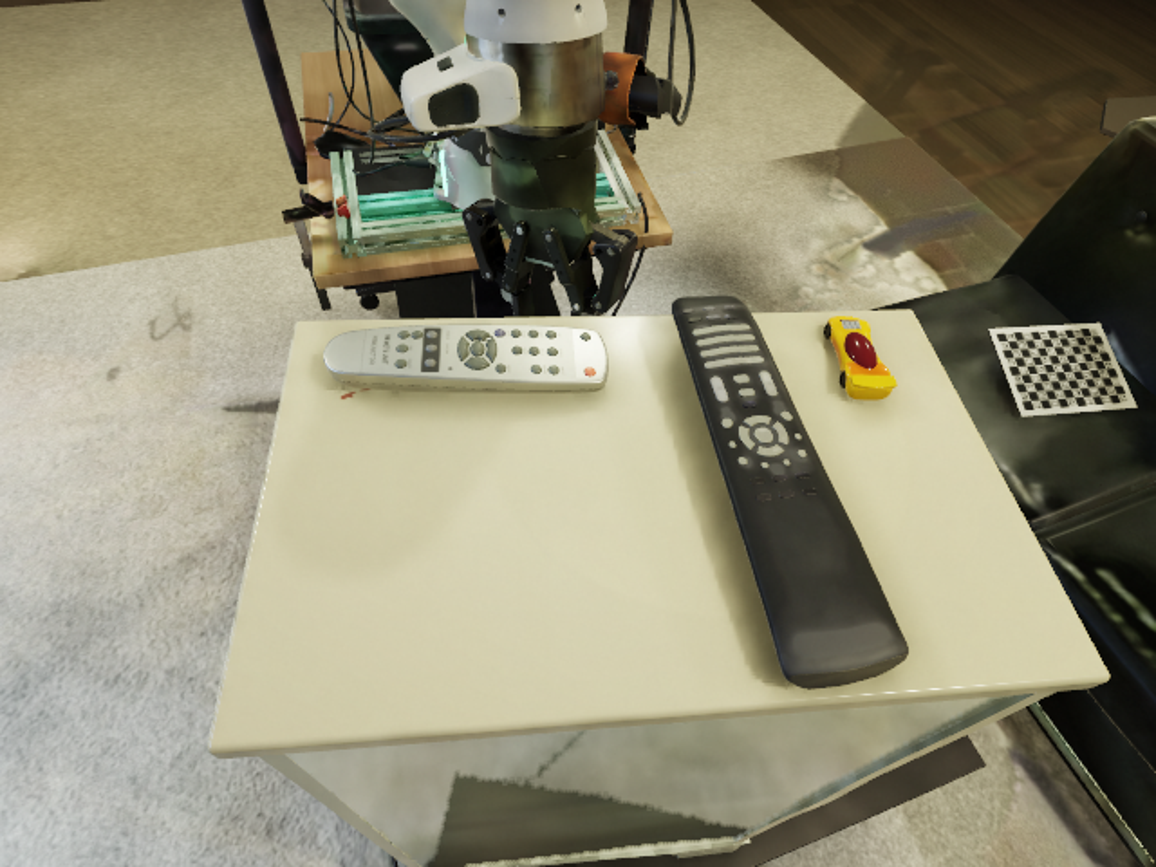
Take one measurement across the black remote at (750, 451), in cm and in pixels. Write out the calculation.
Physical size: about 23.5 cm
Endpoints: (681, 298), (856, 682)
Size in the image = sqrt((856 - 681)^2 + (682 - 298)^2) = 422 px
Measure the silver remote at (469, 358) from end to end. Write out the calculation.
Physical size: about 16.7 cm
Endpoints: (323, 358), (608, 358)
Size in the image = 608 - 323 = 285 px
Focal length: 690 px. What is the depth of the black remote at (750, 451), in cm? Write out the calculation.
Distance = focal length * physical size / size in the image = 690 * 23.5 / 422 = 38.4 cm
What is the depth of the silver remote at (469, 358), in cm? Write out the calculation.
Distance = focal length * physical size / size in the image = 690 * 16.7 / 285 = 40.4 cm
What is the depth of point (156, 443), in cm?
171.8
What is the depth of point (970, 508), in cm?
38.8
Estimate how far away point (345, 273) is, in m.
1.110
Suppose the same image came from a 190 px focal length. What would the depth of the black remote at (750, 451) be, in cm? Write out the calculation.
Distance = focal length * physical size / size in the image = 190 * 23.5 / 422 = 10.6 cm
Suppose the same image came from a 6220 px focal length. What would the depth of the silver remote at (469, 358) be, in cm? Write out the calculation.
Distance = focal length * physical size / size in the image = 6220 * 16.7 / 285 = 364.5 cm
